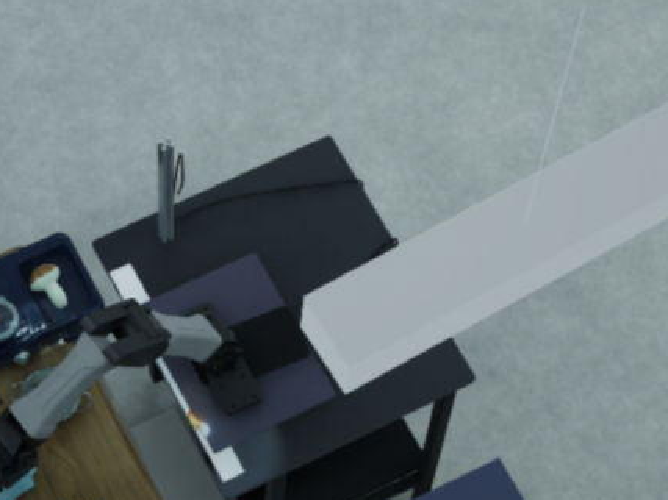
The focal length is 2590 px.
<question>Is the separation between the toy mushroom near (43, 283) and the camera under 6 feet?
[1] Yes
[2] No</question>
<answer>[2]</answer>
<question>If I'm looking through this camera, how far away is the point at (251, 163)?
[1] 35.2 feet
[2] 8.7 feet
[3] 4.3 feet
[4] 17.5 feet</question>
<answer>[4]</answer>
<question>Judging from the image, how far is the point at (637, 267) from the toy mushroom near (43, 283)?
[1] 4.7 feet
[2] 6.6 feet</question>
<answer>[1]</answer>
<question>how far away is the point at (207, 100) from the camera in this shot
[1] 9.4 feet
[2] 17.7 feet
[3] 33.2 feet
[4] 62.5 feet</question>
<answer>[2]</answer>
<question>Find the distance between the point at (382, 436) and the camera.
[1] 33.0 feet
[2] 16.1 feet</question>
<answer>[2]</answer>
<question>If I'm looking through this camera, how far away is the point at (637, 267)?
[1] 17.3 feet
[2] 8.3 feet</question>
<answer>[1]</answer>
